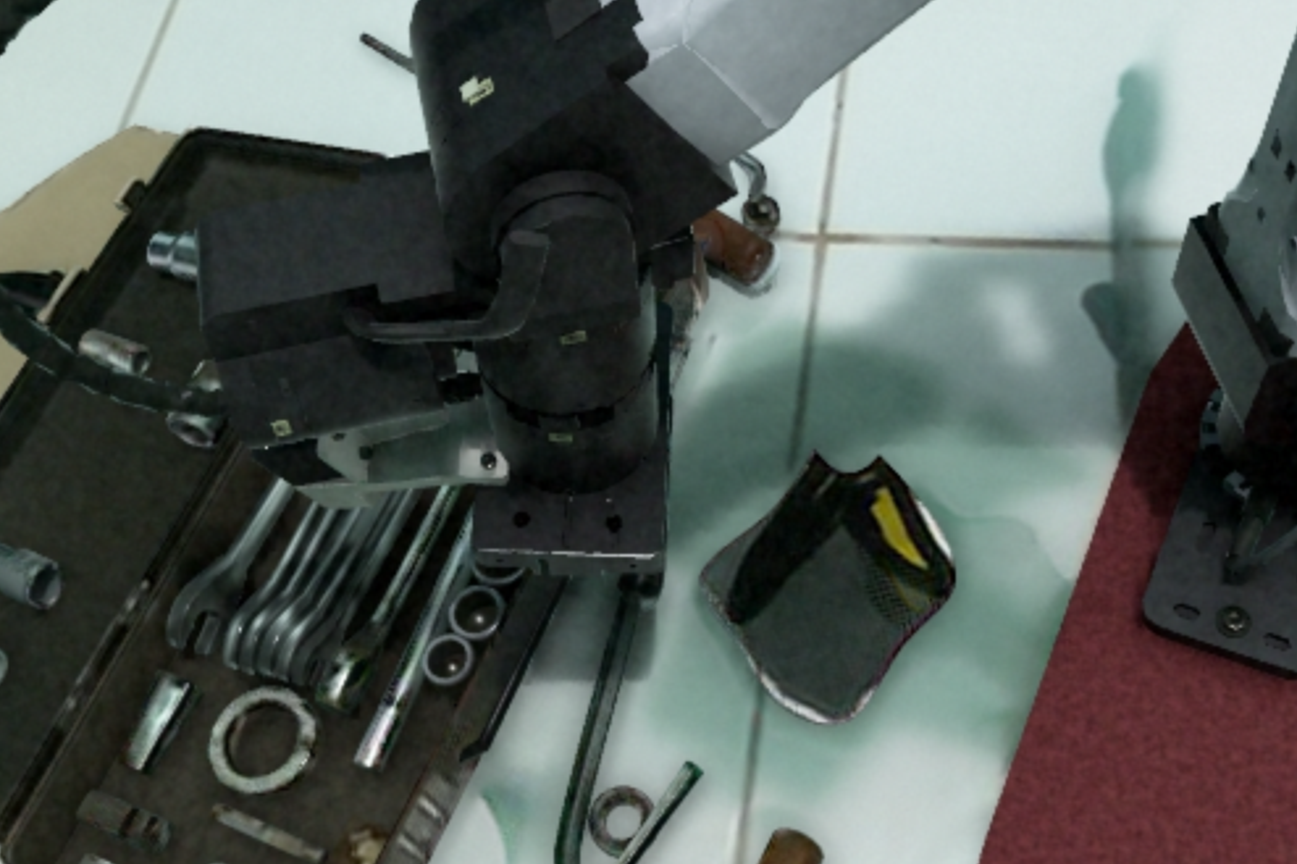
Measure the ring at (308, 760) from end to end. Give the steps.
Real size ≈ 5.0 cm
Edges: (225, 785), (307, 703)
Size in pixels = √((307 - 225)² + (785 - 703)²) = 116 px
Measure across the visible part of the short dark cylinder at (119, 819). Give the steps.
Real size ≈ 4.5 cm
Edges: (81, 803), (170, 841)
Size in pixels = √((170 - 81)² + (841 - 803)²) = 97 px
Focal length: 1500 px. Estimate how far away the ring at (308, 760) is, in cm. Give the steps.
Distance from the camera = focal length × real size / size in pixels = 1500 × 5.0 / 116 = 64.7 cm
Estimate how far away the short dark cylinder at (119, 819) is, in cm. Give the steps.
Distance from the camera = focal length × real size / size in pixels = 1500 × 4.5 / 97 = 69.6 cm
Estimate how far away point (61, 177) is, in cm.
89.6
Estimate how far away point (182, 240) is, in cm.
79.1
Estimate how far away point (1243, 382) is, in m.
0.527
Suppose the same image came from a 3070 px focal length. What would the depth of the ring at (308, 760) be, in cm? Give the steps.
Distance from the camera = focal length × real size / size in pixels = 3070 × 5.0 / 116 = 132.3 cm
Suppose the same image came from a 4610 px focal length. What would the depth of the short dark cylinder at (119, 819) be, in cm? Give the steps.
Distance from the camera = focal length × real size / size in pixels = 4610 × 4.5 / 97 = 213.9 cm
